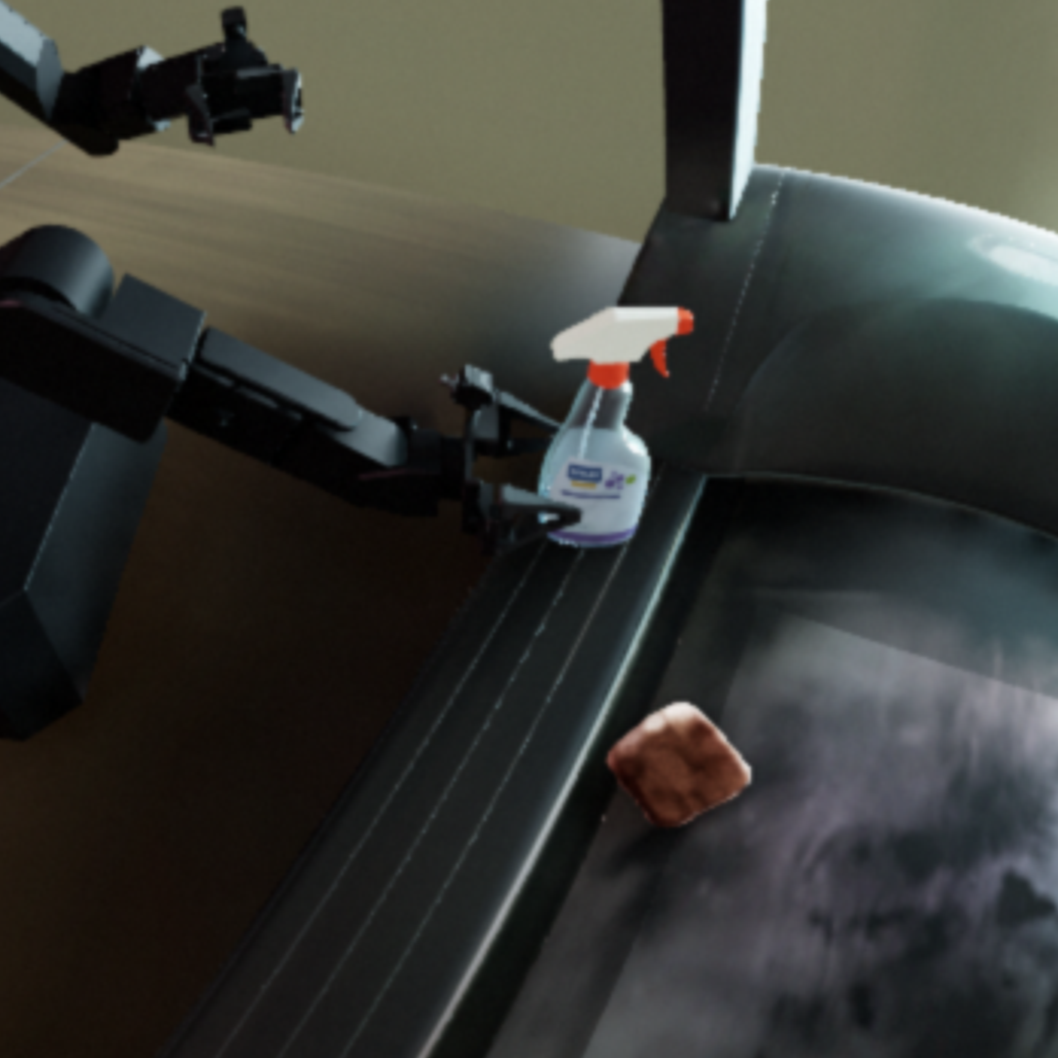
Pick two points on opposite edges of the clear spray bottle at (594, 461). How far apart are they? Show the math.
Real size: about 8.7 cm
Endpoints: (547, 454), (646, 470)
Size in pixels = sqrt((646 - 547)^2 + (470 - 454)^2) = 100 px
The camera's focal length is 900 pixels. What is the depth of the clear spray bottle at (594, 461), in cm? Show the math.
Depth = focal length * real size / size in pixels = 900 * 8.7 / 100 = 78.3 cm
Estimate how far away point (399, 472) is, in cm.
75.2
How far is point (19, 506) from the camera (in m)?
0.934
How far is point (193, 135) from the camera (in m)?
0.938
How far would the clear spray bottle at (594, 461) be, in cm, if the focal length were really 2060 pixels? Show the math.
Depth = focal length * real size / size in pixels = 2060 * 8.7 / 100 = 179.2 cm
